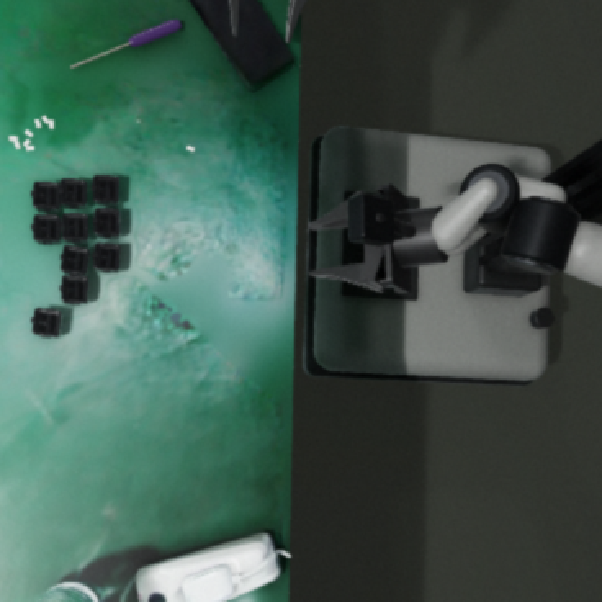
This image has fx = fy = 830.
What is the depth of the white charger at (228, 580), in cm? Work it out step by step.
Real size ≈ 9.0 cm
Edge pixels: (185, 596), (261, 569)
Size in pixels = sqrt((261 - 185)^2 + (596 - 569)^2) = 81 px
Distance = focal length * real size / size in pixels = 830 * 9.0 / 81 = 92.2 cm
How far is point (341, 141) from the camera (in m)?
1.57
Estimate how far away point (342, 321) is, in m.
1.55
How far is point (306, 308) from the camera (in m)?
1.65
